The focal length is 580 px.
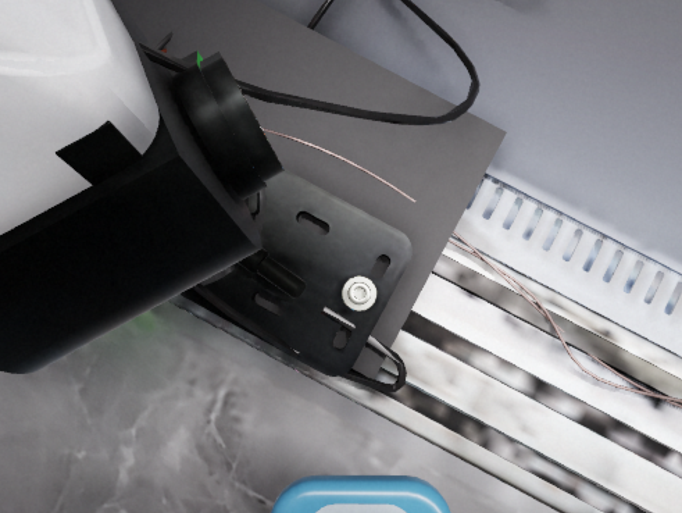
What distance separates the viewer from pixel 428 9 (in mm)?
284

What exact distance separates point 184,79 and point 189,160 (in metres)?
0.034

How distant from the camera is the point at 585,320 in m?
0.266

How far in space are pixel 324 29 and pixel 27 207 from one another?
8.36 inches

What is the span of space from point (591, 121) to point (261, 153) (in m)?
0.199

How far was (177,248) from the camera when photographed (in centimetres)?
12.8

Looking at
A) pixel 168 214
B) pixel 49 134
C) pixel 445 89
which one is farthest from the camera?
pixel 445 89

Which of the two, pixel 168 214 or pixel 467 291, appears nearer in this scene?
pixel 168 214

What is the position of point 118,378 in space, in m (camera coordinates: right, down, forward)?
(-0.104, 0.057, 0.271)

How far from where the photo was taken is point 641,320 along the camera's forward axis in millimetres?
271

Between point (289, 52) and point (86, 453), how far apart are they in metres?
0.209

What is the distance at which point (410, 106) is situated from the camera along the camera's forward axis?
0.870 feet

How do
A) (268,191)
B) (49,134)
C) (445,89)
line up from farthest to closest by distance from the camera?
1. (445,89)
2. (268,191)
3. (49,134)

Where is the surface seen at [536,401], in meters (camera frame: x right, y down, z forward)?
(0.090, 0.066, 0.264)

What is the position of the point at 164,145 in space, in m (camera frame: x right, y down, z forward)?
(-0.032, -0.020, 0.107)

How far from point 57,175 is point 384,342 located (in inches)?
6.96

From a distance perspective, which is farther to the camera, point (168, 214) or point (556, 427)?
point (556, 427)

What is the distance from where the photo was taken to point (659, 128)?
0.276m

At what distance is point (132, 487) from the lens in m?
0.266

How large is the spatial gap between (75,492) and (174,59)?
0.218m

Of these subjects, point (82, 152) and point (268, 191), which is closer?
point (82, 152)

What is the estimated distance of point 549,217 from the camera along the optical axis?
278mm

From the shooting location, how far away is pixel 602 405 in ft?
0.861
